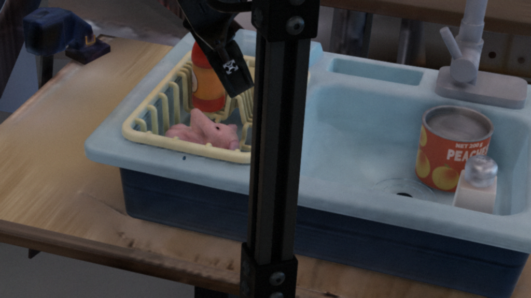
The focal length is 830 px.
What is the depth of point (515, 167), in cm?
78.7
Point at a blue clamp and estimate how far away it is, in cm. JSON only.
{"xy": [45, 40], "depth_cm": 95.8}
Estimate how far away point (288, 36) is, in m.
0.375
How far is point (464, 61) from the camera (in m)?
0.765
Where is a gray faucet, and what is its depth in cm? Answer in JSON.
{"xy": [494, 89], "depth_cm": 80.6}
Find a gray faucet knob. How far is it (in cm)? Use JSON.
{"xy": [464, 65], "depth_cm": 76.7}
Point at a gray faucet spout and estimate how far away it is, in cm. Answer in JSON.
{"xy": [474, 25], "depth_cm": 78.8}
